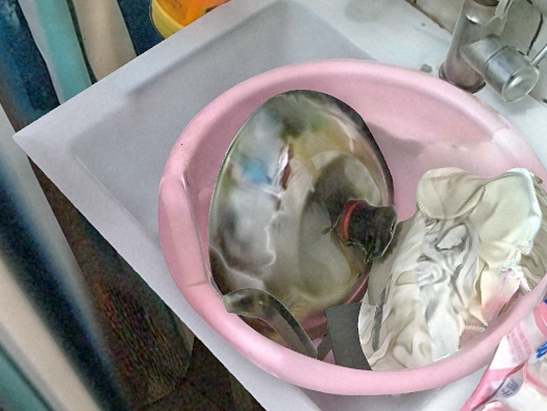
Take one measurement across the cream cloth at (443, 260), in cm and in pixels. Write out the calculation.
Actual span ~ 22.7 cm
Endpoints: (358, 332), (541, 179)
Apparent span = sqrt((541 - 358)**2 + (332 - 179)**2) = 239 px
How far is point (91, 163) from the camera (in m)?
0.755
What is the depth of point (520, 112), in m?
0.738
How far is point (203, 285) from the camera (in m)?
0.621
